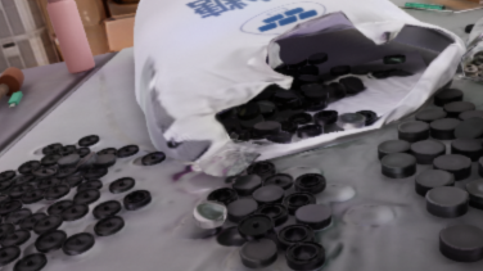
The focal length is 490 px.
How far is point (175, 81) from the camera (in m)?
0.730
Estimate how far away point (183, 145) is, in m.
0.658
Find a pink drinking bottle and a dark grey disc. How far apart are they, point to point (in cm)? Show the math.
Pink drinking bottle: at (62, 7), depth ≈ 123.8 cm
Dark grey disc: at (251, 257), depth ≈ 43.1 cm
Offset in the image plane ≈ 63.6 cm
Depth offset = 123.8 − 43.1 = 80.7 cm
Straight-line distance = √(offset in the image plane² + depth offset²) = √(63.6² + 80.7²) = 102.7 cm
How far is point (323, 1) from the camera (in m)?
0.821
